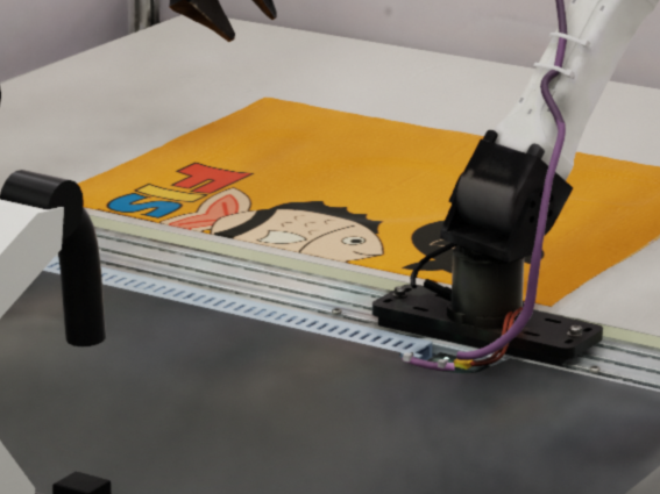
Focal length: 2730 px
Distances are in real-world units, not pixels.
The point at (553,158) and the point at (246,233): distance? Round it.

0.4 metres

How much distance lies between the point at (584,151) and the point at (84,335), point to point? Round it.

1.1 metres

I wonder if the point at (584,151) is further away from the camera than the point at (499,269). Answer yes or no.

yes

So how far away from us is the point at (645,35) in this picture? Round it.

3.1 metres

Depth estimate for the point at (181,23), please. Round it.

3.4 metres

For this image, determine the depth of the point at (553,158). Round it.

2.3 metres

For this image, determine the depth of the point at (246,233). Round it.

2.6 metres

